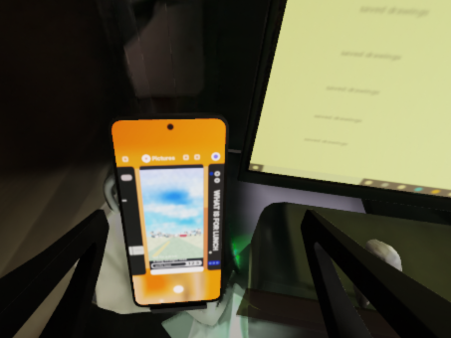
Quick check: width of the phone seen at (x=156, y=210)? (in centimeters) 8cm.
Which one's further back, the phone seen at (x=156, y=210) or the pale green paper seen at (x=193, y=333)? The pale green paper.
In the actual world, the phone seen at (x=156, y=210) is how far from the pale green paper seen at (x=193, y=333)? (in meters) 0.12m.
